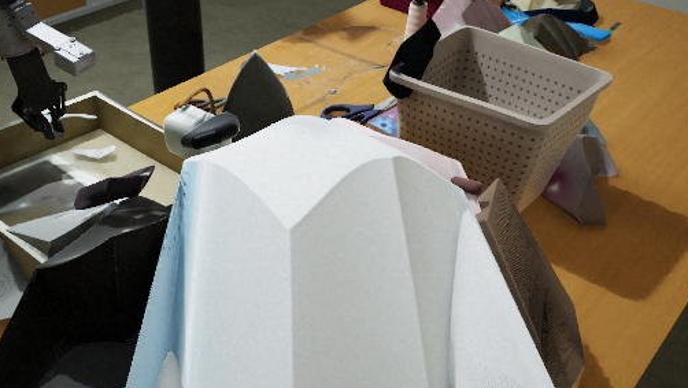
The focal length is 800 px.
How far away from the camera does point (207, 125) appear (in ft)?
3.515

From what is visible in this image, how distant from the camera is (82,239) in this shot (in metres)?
1.030

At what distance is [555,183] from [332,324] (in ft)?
2.195

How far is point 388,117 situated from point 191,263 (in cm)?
69.6

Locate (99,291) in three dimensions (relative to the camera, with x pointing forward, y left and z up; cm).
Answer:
(95.9, 29.5, -11.7)

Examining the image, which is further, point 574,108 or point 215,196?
point 574,108

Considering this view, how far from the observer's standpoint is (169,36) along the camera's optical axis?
72.98 inches

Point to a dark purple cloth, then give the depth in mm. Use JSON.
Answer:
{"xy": [117, 192], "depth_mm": 1070}

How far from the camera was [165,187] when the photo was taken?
1.310 m

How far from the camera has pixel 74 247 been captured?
100.5 centimetres

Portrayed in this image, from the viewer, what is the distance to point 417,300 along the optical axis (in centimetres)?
85.3

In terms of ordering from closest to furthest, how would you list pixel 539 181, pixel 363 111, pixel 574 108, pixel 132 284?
pixel 132 284
pixel 574 108
pixel 539 181
pixel 363 111

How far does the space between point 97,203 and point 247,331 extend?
1.249 ft

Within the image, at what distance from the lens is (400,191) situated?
0.904 metres

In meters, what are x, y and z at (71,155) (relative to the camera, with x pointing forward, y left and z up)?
(1.377, 0.470, 0.066)

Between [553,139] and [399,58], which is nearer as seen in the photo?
[553,139]

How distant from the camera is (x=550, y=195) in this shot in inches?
51.72

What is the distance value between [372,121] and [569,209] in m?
0.414
